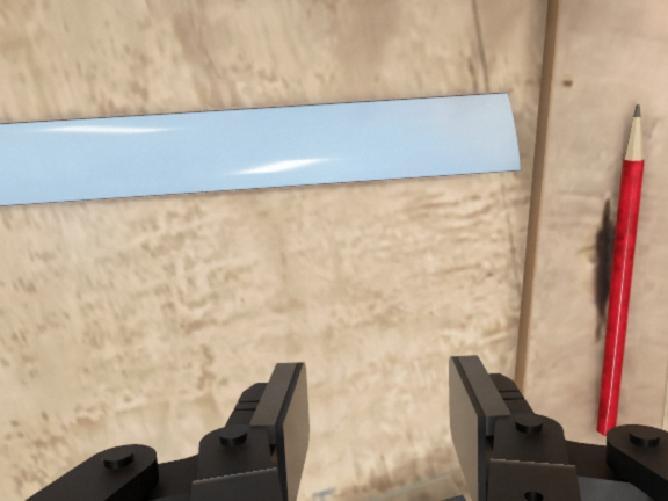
Q: Along the gripper's pointing direction, would the red pencil at (621, 271) lie beyond a 0.07 m advance? (yes/no)
A: yes
Q: How far ahead of your fingertips is the long blue strip at (40, 175), counting only the way the gripper faces?
A: Looking down the gripper's axis, the fingertips are behind the long blue strip at (40, 175) by 0.146 m.
Q: how far pixel (329, 41) from gripper fingers
A: The straight-line distance between the gripper tips and pixel (329, 41) is 0.181 m.
Q: In the picture from the camera on the wrist, what's the up/down difference between the long blue strip at (40, 175) and the gripper's direction line?
A: In gripper coordinates, the vertical delta from the gripper's pointing axis to the long blue strip at (40, 175) is 0.047 m up.
Q: How far is pixel (244, 144) from the fingertips, broken down into sideways, up-down and forward-back?
A: Seen from the gripper's frame, the fingertips reach pixel (244, 144) by moving 0.059 m to the left, 0.061 m up and 0.145 m forward.
